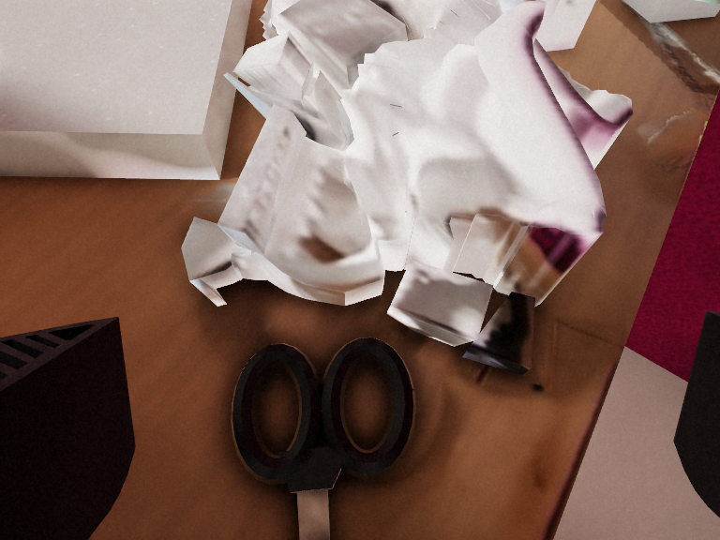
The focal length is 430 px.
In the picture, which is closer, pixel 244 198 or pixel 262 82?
pixel 244 198

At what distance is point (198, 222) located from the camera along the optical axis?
18.4 centimetres

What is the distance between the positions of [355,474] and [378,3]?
19.3 cm

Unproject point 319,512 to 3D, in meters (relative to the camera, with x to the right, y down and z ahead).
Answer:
(-0.013, 0.077, 0.137)

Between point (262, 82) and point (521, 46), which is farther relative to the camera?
point (262, 82)

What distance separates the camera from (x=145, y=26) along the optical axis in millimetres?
224

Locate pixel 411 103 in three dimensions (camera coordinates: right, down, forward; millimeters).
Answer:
(19, -62, 161)

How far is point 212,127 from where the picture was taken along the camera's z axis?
20.0 centimetres

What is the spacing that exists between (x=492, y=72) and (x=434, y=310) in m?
0.080

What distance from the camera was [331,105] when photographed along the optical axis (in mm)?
209

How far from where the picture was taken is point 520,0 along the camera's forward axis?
0.557ft

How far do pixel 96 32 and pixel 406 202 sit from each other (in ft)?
0.620

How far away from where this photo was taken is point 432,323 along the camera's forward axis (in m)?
0.157

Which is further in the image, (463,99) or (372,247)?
(372,247)

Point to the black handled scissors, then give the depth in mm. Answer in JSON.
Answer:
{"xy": [317, 420], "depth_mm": 148}

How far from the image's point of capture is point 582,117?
154mm

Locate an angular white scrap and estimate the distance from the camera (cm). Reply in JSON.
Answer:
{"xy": [257, 188], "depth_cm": 16.5}

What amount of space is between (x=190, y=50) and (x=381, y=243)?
142 millimetres

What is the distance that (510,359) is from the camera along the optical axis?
0.158 metres

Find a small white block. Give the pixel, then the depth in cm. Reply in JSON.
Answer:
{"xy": [426, 292], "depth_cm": 16.1}
